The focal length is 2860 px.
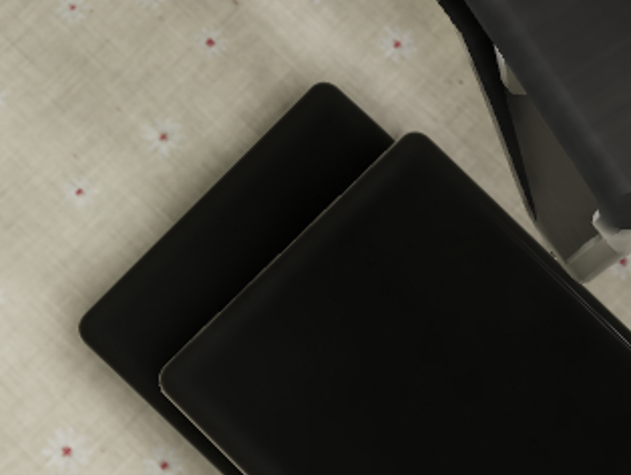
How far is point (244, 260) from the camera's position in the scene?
1.888 feet

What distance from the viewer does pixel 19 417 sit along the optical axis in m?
0.577

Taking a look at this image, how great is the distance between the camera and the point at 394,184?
1.867 ft

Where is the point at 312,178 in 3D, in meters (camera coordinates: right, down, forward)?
(-0.001, -0.012, 0.580)

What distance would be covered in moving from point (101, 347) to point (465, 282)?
2.90 inches

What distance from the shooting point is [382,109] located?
59.4 centimetres

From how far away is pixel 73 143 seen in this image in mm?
591

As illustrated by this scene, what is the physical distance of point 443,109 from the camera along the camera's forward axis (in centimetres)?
59.5

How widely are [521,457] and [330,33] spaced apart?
0.102 metres

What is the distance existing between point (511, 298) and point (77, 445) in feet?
0.302

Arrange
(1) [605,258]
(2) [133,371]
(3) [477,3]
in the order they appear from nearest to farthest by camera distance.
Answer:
(3) [477,3] < (1) [605,258] < (2) [133,371]

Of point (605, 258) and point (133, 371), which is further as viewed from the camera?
point (133, 371)

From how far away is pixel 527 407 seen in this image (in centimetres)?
55.9

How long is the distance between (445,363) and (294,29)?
83 millimetres

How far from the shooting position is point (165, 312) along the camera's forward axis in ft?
1.879

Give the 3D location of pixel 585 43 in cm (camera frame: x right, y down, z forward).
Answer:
(2.7, -2.0, 28.9)

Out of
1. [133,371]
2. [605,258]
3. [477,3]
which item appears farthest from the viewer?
[133,371]

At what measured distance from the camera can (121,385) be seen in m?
0.579

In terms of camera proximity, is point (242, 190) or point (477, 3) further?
point (242, 190)

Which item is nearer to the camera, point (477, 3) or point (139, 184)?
point (477, 3)

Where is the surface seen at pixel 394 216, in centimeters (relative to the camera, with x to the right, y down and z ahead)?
(1.6, -0.4, 56.7)

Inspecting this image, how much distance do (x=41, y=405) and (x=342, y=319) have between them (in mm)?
65
